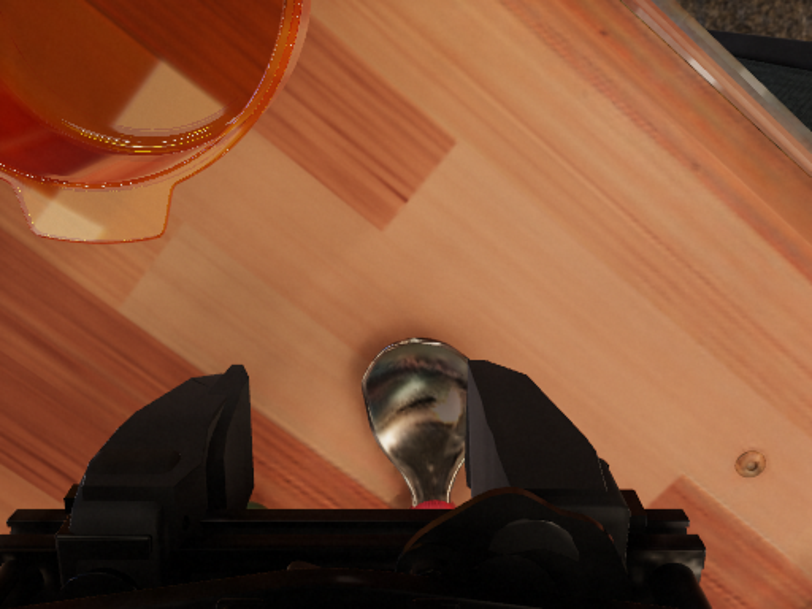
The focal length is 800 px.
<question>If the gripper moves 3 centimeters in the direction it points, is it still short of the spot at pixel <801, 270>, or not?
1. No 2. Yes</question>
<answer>2.</answer>
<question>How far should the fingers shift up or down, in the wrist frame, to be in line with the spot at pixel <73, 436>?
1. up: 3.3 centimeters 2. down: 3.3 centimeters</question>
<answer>2.</answer>
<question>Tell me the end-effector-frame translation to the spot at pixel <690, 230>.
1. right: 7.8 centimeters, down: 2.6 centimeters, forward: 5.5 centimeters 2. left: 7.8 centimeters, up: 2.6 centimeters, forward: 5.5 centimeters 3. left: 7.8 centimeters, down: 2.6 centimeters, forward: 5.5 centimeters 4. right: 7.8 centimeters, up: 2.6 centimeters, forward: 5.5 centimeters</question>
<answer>4.</answer>
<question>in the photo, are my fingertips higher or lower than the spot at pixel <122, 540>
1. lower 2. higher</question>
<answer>2.</answer>
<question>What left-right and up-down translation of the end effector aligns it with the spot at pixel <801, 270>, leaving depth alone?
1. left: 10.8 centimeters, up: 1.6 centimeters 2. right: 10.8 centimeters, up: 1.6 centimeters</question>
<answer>2.</answer>
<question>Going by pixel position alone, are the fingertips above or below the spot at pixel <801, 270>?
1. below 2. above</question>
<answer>1.</answer>
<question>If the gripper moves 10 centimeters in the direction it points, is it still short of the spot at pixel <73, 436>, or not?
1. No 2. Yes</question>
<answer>1.</answer>
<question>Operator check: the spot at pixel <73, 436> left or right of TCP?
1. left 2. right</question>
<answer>1.</answer>
